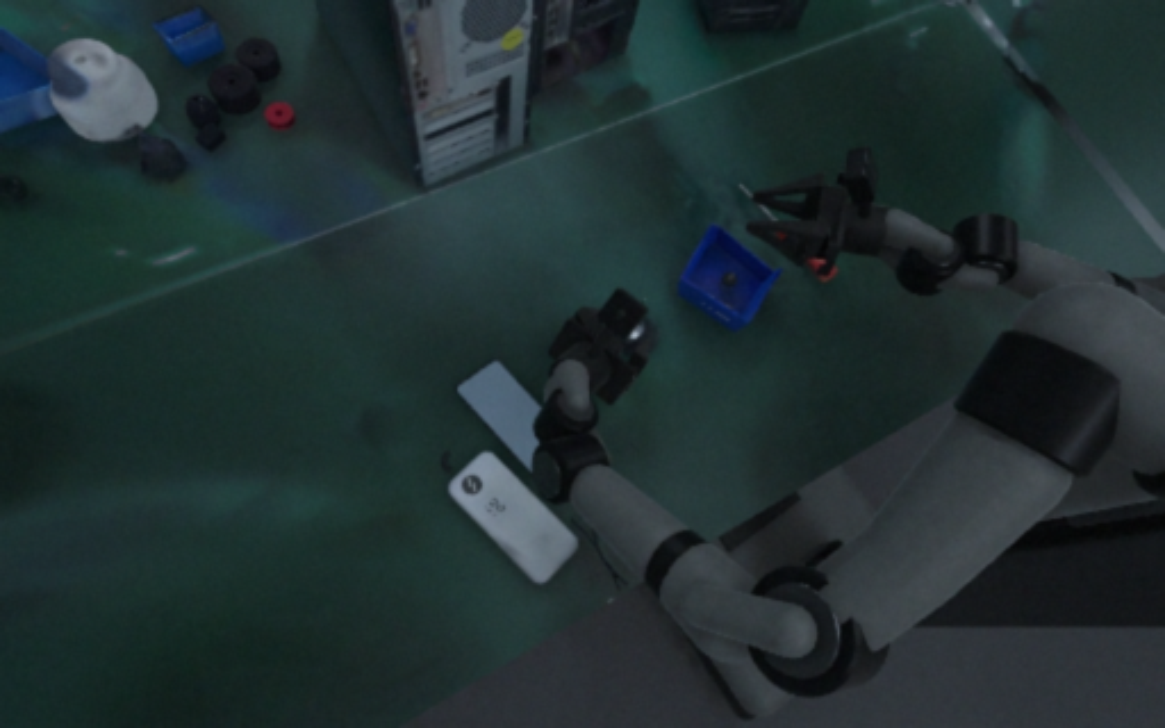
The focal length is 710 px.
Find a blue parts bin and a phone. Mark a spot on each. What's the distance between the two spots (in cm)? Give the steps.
Blue parts bin: pixel (758, 280), depth ≈ 100.7 cm
Phone: pixel (508, 426), depth ≈ 87.8 cm
Offset across the image ≈ 39.4 cm
Depth offset = 100.7 - 87.8 = 12.9 cm
Total distance = √(offset across the image² + depth offset²) = √(39.4² + 12.9²) = 41.5 cm
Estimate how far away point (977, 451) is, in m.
0.447
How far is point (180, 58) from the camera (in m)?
0.994
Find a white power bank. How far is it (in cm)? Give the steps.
Location: (533, 528)
Edge pixels: (464, 468), (561, 566)
Span in the image = √((561 - 464)² + (566 - 468)²) = 138 px
Real span ≈ 16.2 cm
Distance = focal length · real span / span in the image = 710 · 16.2 / 138 = 83.3 cm
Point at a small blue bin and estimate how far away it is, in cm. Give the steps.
Location: (201, 35)
Edge pixels: (166, 47), (216, 22)
Span in the image = √((216 - 166)² + (47 - 22)²) = 56 px
Real span ≈ 7.9 cm
Distance = focal length · real span / span in the image = 710 · 7.9 / 56 = 100.2 cm
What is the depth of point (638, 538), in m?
0.611
